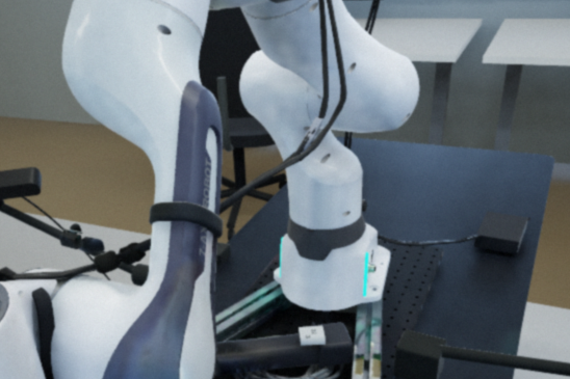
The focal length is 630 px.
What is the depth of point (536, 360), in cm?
82.7
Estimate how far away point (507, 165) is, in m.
1.576
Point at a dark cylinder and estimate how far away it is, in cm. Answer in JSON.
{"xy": [328, 339], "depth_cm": 94.1}
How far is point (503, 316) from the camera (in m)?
1.067
